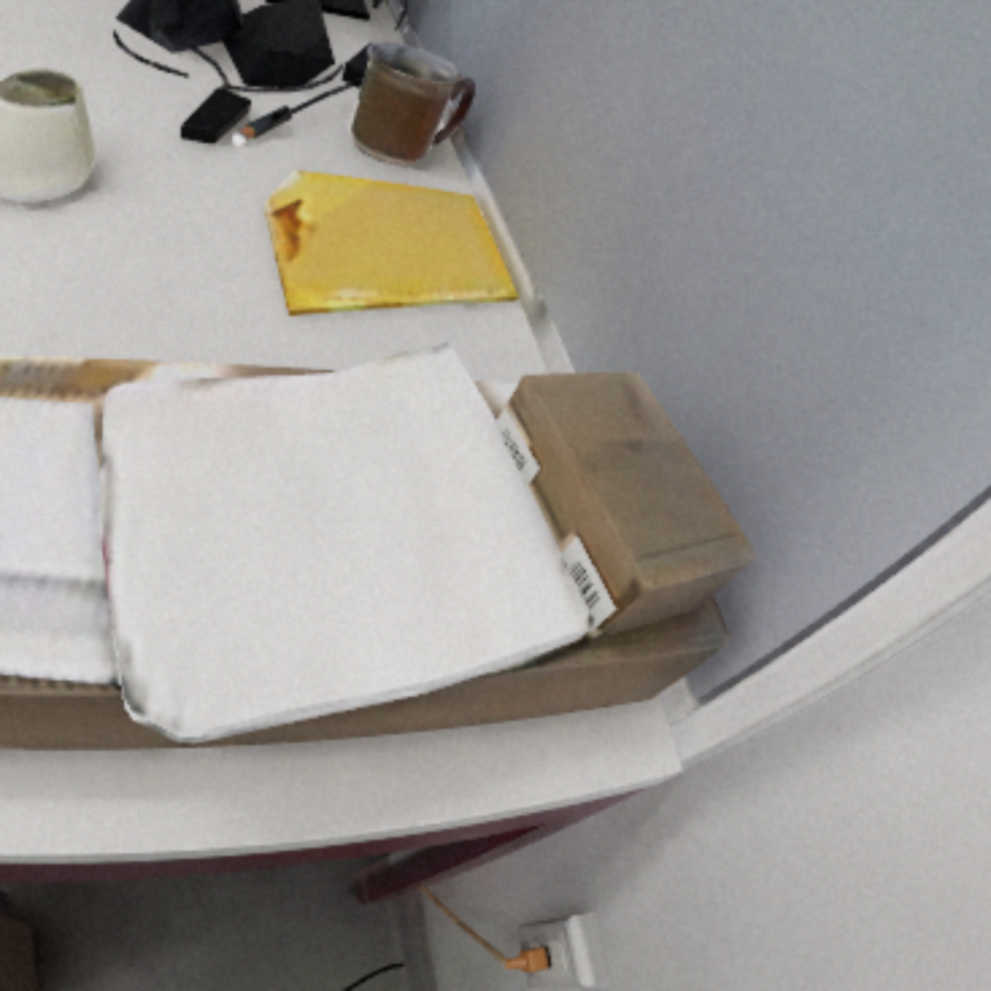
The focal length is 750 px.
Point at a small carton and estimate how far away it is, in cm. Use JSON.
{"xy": [625, 568], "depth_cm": 32.1}
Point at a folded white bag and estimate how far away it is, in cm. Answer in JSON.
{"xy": [255, 487], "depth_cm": 32.7}
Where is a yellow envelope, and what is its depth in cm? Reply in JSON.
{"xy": [344, 257], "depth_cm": 61.5}
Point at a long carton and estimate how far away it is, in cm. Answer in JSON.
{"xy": [606, 662], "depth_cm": 35.5}
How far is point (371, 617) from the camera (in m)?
0.307
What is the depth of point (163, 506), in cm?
30.9
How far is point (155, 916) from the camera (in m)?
0.888
